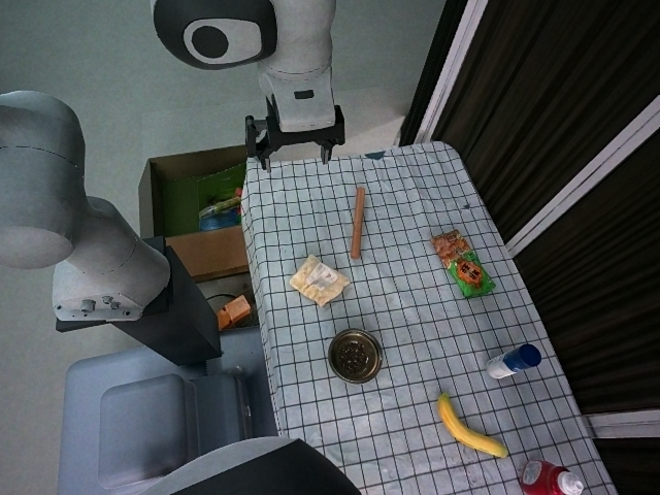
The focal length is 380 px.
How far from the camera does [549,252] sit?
3.366ft

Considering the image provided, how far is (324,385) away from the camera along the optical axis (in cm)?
90.8

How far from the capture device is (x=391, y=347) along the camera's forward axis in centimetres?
96.3

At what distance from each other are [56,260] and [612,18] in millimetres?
1007

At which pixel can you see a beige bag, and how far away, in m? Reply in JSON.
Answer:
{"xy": [328, 283], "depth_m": 1.000}

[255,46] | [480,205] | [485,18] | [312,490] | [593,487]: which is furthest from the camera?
[480,205]

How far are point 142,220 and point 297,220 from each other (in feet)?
2.62

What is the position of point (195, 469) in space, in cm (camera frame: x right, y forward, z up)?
(-5.2, 14.5, -8.6)

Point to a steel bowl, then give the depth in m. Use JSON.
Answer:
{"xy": [371, 342], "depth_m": 0.931}

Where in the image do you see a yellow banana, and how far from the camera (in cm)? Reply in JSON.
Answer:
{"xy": [456, 428], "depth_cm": 85.5}

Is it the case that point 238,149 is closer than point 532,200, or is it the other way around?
point 532,200

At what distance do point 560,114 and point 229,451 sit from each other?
100.1 centimetres

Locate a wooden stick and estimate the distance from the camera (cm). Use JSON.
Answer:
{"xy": [355, 256], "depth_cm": 105.2}

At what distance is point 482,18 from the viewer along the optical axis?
989 mm

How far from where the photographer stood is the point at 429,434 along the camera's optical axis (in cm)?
87.4

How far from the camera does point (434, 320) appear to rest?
1.00 m

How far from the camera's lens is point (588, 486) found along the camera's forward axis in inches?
33.21

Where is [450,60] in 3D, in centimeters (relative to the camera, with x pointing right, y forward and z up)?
(36.0, 112.6, 56.1)

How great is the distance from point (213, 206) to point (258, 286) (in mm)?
587

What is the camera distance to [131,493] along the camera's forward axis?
90.8cm

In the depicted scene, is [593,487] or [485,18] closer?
[593,487]
